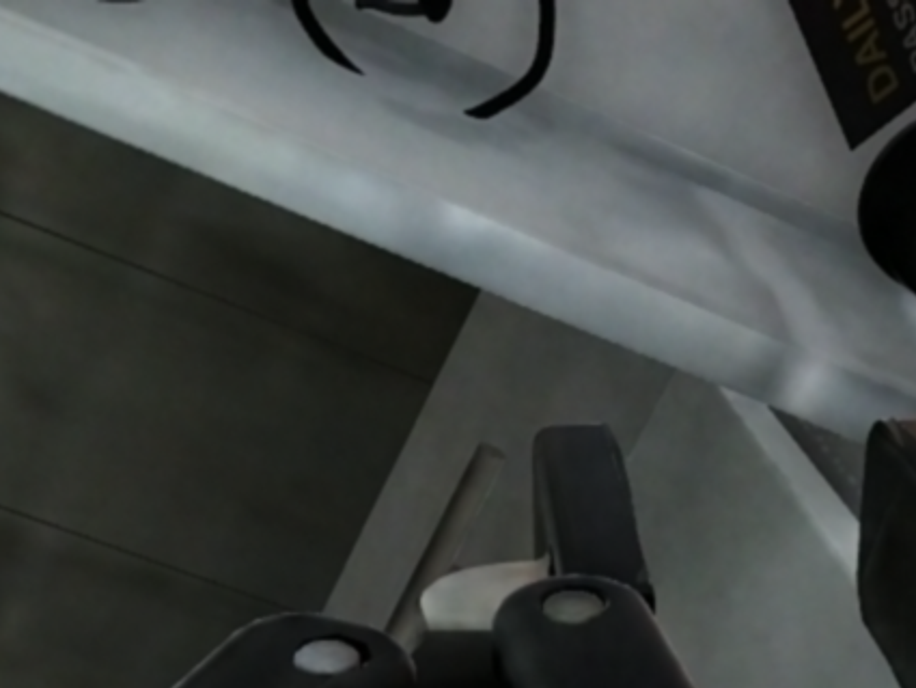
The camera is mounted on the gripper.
Q: In which lateral direction, left or right, does the thin black curved band at x=490, y=111 sit relative to the gripper?
A) right B) left
A: B) left
Q: how far is the hand from pixel x=794, y=628 at the finger tips
A) 0.419 m B) 0.206 m
A: B) 0.206 m
Q: Horizontally speaking, is pixel x=361, y=78 right of the tool tip?
A) Yes B) No
A: B) No
